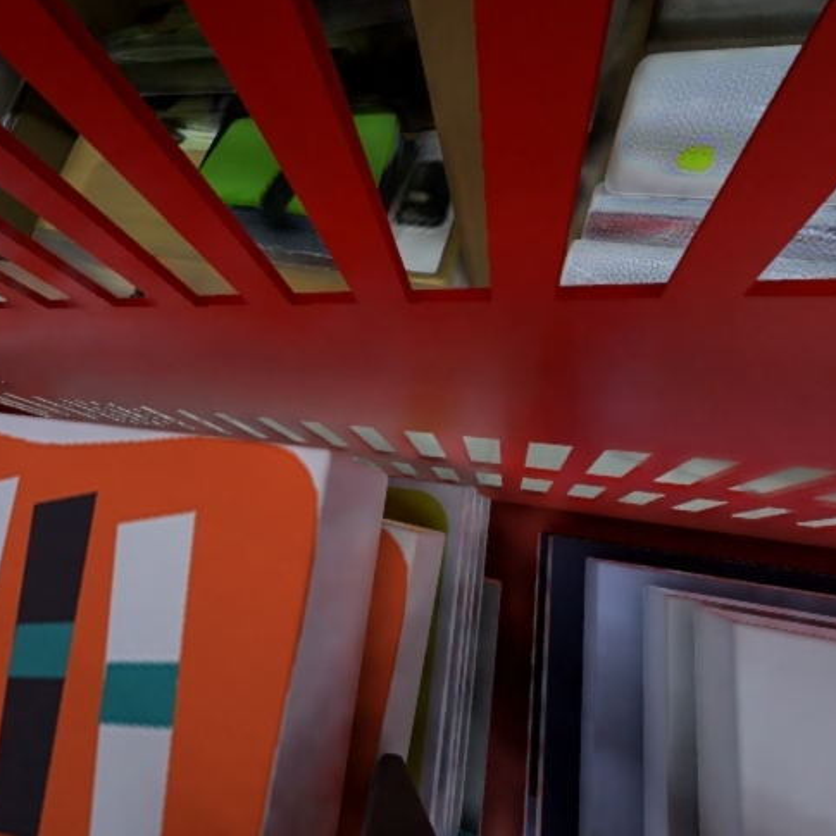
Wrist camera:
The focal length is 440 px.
With respect to the gripper tips, the lateral displacement of the pale lavender slab near 607,673 is 58 mm to the right.
For the TCP to aim directly at the thin whitish-grey box near 442,797, the required in-plane correction is 18 mm to the right and 42 mm down.
With respect to the gripper tips, the lateral displacement of the orange marker box near 399,592 is 2 mm to the right.
Lining my fingers up with the point at 674,233 takes a sideways move of 175 mm to the right.
Depth-wise, along the approach, the orange marker box near 399,592 lies in front of the fingers by 10 mm.
